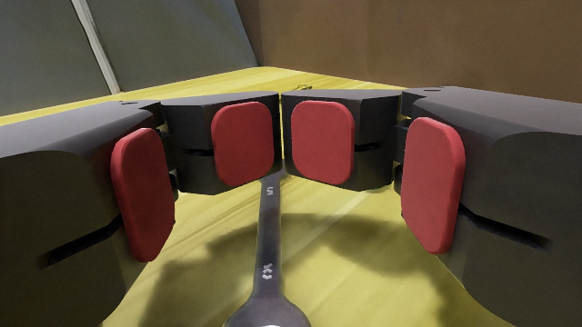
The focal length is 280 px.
Camera distance of the point at column 485, row 265?
Close to 6.1 cm.
Estimate how far from the lens the point at column 579, row 28 is.
It's about 29.6 cm away.
distance from the point at column 579, row 28 to the point at column 485, row 265?
Estimated: 38.6 cm.
How far away from the viewer does the point at column 100, row 282 sit?
It's roughly 6.2 cm from the lens.
How much distance separates the camera from the point at column 346, row 224?
I'd say 16.2 cm.
